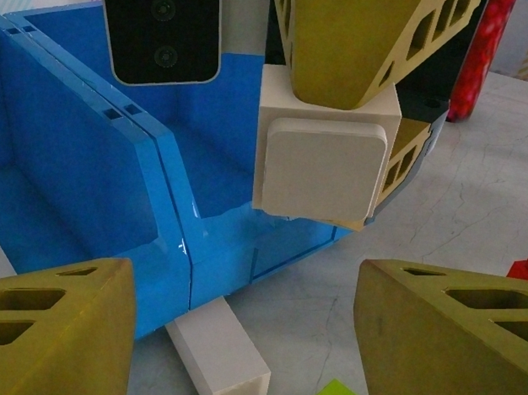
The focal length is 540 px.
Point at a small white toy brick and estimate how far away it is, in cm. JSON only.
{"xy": [293, 142], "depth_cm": 12.2}
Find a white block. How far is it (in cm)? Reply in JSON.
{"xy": [227, 382], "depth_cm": 25.7}
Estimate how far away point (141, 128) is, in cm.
26.4
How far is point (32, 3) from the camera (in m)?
0.606
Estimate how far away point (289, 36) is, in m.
0.131
